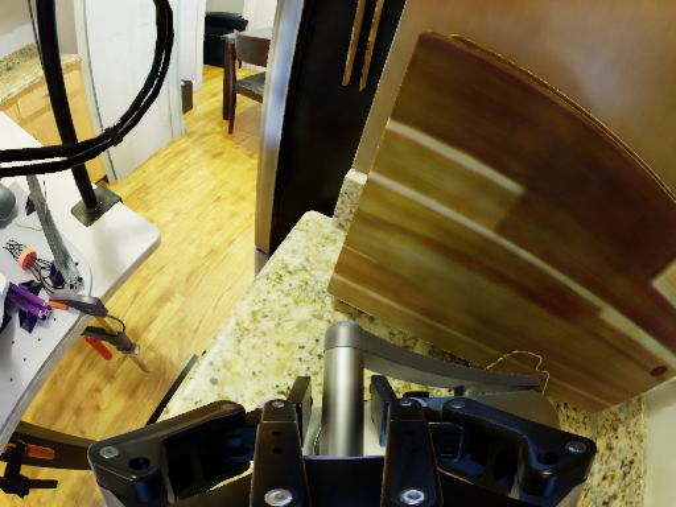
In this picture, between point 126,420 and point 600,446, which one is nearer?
point 600,446

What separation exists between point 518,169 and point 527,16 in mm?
190

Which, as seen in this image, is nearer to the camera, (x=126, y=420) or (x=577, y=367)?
(x=577, y=367)

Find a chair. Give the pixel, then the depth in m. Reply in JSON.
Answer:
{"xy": [256, 45], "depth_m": 1.466}

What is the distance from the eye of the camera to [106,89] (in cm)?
112.3

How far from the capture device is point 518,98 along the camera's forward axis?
14.5 centimetres

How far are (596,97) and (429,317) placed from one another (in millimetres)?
318

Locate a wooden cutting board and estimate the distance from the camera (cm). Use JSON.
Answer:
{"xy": [456, 209], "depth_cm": 22.0}

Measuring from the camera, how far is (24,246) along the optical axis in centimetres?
31.0

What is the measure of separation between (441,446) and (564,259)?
0.658ft

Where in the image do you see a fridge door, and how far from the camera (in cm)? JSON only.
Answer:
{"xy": [266, 193], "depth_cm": 54.6}

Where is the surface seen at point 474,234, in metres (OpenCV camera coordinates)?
(0.111, -0.016, 0.228)

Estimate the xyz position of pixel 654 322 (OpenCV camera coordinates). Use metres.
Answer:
(0.330, 0.072, 0.183)

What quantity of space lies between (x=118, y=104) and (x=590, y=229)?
2008 mm

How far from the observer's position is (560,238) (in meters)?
0.192

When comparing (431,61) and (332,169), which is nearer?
(431,61)

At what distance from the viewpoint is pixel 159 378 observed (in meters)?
1.003

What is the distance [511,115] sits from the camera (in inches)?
6.09

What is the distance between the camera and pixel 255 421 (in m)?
0.092

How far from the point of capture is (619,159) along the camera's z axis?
0.131 metres
